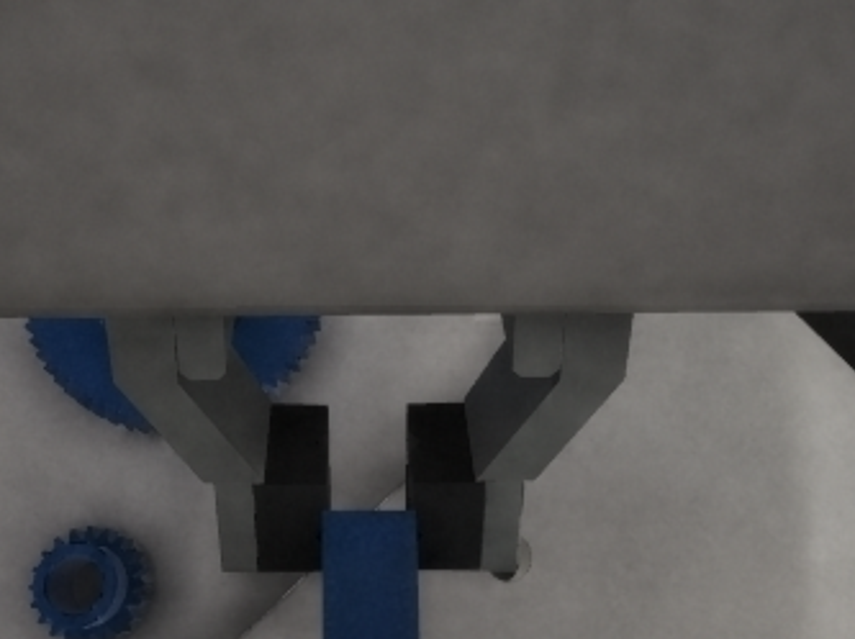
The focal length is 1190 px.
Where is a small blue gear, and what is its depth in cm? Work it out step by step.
Position in the image: (44, 596)
Edge pixels: (33, 594), (140, 579)
Apparent span = sqrt((140 - 33)^2 + (594 - 579)^2) = 108 px
Real span ≈ 2.1 cm
Depth = focal length * real span / apparent span = 1190 * 2.1 / 108 = 23.1 cm
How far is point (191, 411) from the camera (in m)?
0.146
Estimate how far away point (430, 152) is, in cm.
12.1
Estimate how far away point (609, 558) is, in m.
0.225
